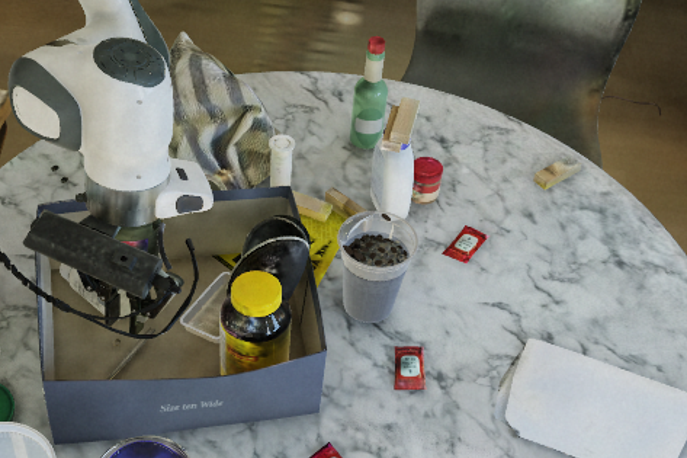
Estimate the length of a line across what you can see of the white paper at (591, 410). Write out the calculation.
Physical size ~ 22.9 cm
Edge pixels: (501, 378), (683, 444)
Size in the image = sqrt((683 - 501)**2 + (444 - 378)**2) = 194 px
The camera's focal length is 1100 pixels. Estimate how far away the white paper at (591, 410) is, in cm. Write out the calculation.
Distance = focal length * physical size / size in the image = 1100 * 22.9 / 194 = 129.8 cm
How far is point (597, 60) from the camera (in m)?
2.191
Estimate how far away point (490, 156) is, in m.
1.633
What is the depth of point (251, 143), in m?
1.506
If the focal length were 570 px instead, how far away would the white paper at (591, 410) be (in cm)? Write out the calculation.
Distance = focal length * physical size / size in the image = 570 * 22.9 / 194 = 67.3 cm
